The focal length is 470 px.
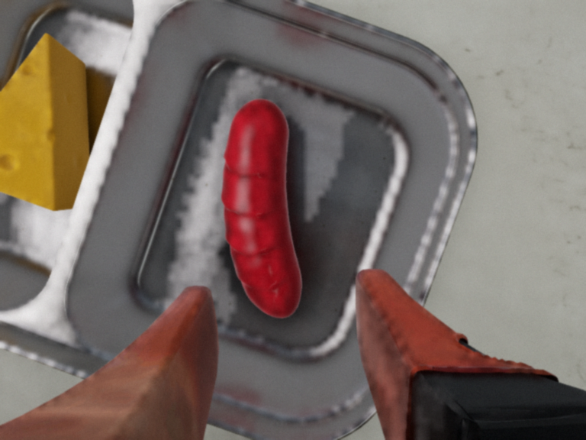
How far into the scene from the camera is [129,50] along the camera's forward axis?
0.566 feet

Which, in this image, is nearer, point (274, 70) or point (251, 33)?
point (251, 33)

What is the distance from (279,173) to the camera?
0.650ft

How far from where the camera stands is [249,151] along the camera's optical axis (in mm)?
193

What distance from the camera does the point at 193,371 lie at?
0.325 ft

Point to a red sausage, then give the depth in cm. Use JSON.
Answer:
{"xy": [262, 161], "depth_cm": 19.3}

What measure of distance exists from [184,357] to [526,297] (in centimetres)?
18.4

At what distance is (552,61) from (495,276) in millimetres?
103

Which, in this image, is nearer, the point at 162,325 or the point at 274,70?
the point at 162,325

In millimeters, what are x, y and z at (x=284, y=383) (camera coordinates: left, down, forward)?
(4, 70, 199)

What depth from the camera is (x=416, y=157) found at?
0.676ft

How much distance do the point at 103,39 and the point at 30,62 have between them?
43 mm

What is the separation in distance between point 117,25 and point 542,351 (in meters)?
0.25

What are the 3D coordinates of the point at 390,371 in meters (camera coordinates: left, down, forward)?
(-0.019, 0.030, 0.091)

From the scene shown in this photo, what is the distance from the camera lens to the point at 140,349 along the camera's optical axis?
0.291 feet

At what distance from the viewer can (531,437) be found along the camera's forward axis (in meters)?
0.05

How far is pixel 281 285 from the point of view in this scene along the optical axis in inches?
7.70
